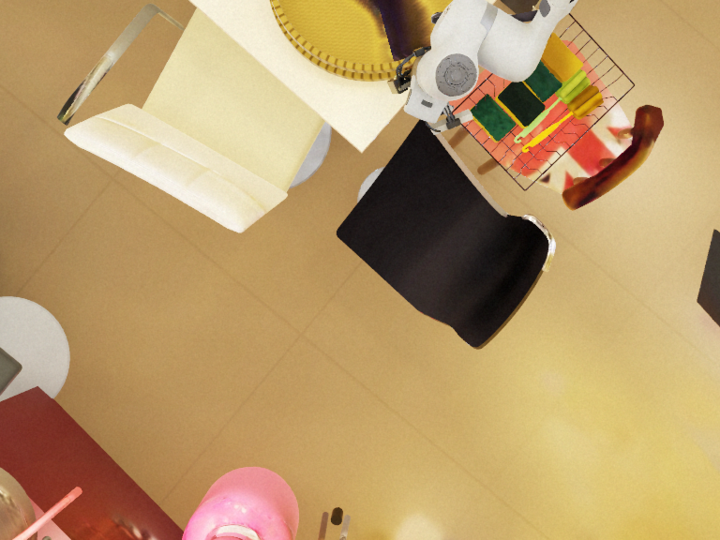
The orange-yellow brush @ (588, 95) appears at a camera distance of 2.09 m.
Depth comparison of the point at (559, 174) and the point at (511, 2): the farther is the point at (511, 2).
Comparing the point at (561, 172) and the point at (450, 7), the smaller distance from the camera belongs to the point at (450, 7).
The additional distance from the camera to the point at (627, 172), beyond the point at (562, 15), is 0.64 m.
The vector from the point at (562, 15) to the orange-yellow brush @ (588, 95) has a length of 0.75 m.
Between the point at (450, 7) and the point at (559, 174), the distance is 0.82 m.
